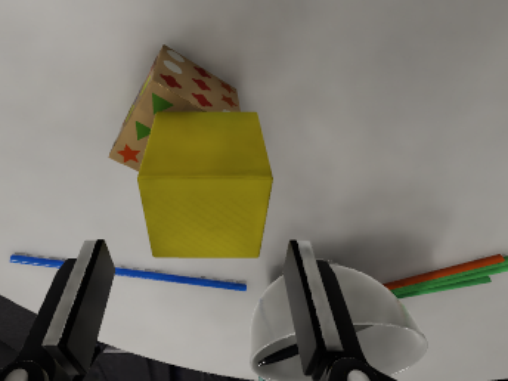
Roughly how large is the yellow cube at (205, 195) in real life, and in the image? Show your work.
Physical span ≈ 6.7 cm
Endpoints: (205, 112), (205, 258)
Span in the image = 258 - 112 = 146 px
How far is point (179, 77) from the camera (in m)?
0.157
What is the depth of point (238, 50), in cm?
18.2
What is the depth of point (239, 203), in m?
0.116
